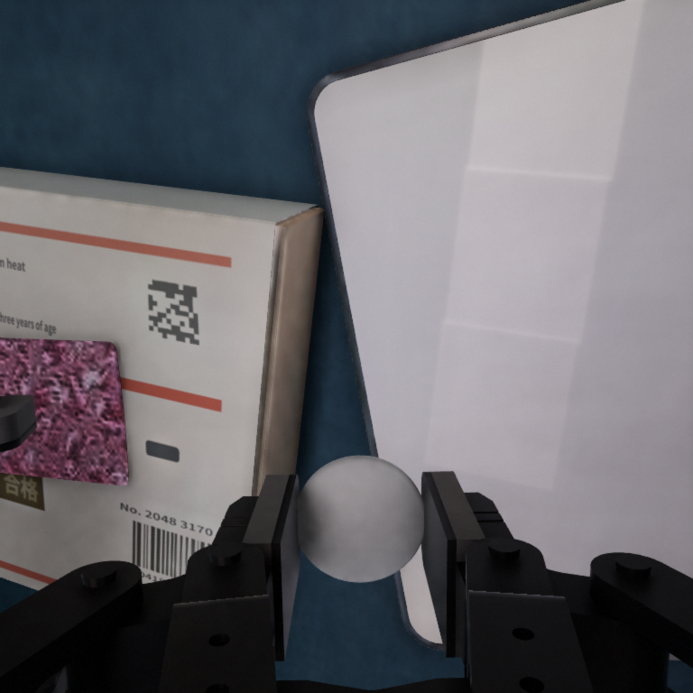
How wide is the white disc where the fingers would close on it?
2.8 cm
